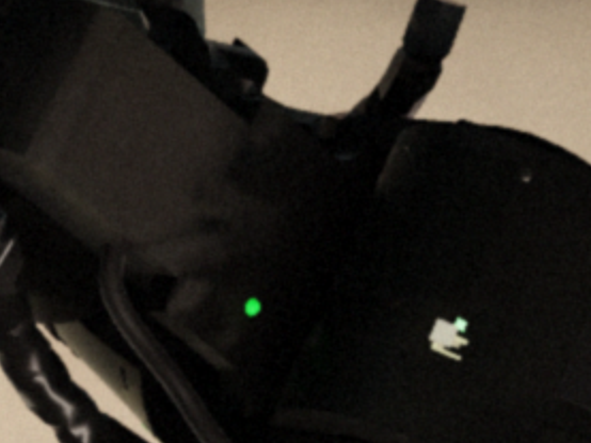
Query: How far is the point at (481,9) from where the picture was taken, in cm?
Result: 132
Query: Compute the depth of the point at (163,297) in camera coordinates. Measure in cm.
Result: 87
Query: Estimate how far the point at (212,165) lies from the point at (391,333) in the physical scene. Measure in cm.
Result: 5
